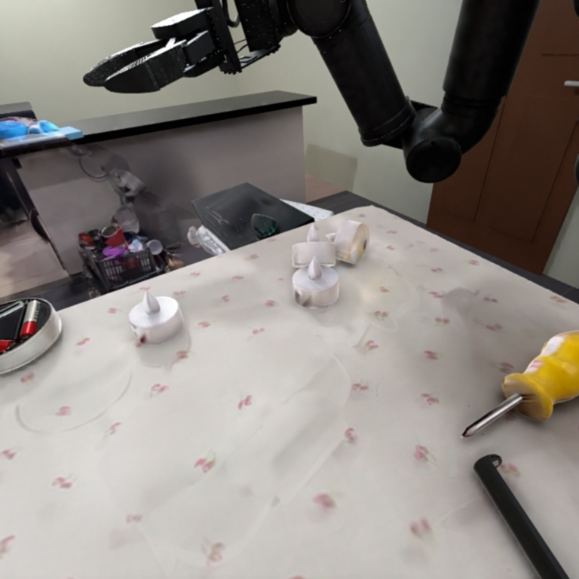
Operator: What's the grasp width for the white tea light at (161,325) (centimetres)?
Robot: The estimated width of the white tea light at (161,325) is 3.9 cm.
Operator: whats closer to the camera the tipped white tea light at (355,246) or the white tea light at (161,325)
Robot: Of the tipped white tea light at (355,246) and the white tea light at (161,325), the one in front from the camera's view is the white tea light.
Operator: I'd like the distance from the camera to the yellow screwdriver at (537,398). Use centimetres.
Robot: Seen from the camera, the yellow screwdriver at (537,398) lies at a depth of 18.2 cm.
